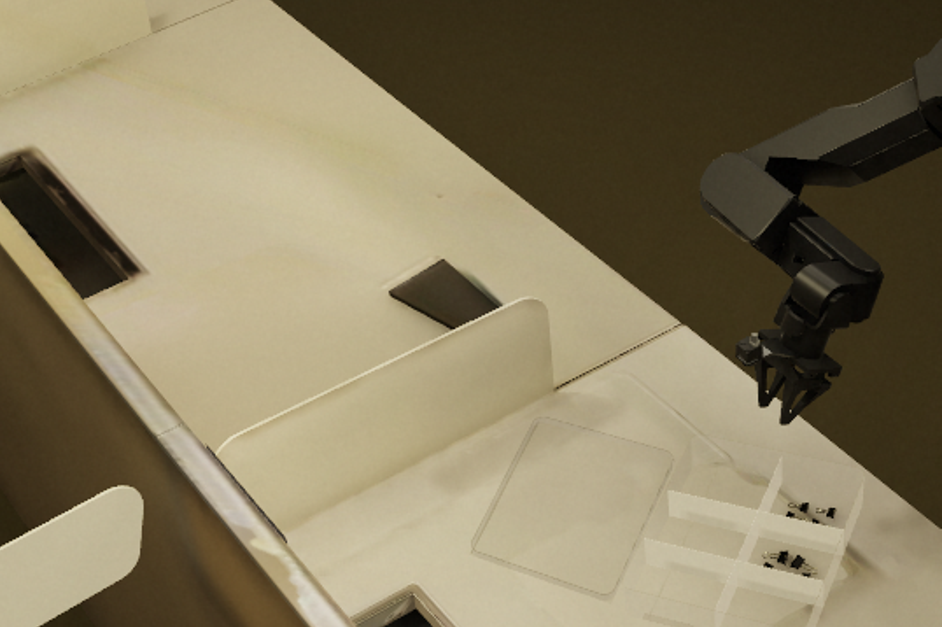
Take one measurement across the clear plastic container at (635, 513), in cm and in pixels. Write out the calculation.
Actual span ≈ 47.2 cm
Endpoints: (502, 479), (838, 566)
Span in the image = √((838 - 502)² + (566 - 479)²) = 347 px
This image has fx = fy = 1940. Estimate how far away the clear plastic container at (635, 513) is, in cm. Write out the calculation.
Distance = focal length × actual span / span in the image = 1940 × 47.2 / 347 = 263.9 cm
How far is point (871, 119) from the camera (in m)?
2.541
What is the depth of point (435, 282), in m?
3.115
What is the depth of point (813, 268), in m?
2.461
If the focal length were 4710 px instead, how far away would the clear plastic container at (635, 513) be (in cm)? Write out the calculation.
Distance = focal length × actual span / span in the image = 4710 × 47.2 / 347 = 640.7 cm
